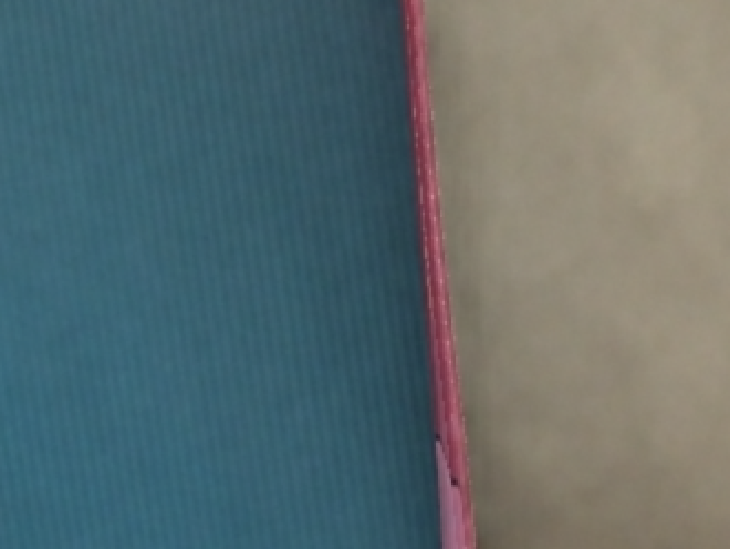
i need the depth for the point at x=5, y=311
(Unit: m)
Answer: 0.221 m from the camera.
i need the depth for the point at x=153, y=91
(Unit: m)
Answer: 0.221 m from the camera.
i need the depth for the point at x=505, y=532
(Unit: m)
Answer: 0.219 m from the camera.
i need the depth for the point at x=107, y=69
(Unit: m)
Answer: 0.221 m from the camera.
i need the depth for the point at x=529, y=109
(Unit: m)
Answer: 0.218 m from the camera.
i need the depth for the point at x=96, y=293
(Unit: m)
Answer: 0.221 m from the camera.
